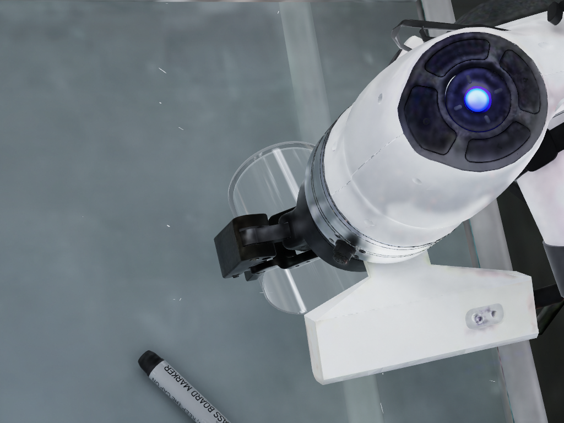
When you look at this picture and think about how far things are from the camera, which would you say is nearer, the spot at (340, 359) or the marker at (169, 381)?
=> spot at (340, 359)
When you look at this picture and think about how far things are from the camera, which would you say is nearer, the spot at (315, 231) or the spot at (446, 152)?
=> spot at (446, 152)
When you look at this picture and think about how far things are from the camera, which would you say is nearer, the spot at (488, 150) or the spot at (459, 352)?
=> spot at (488, 150)
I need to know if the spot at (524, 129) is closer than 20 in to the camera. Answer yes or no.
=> no
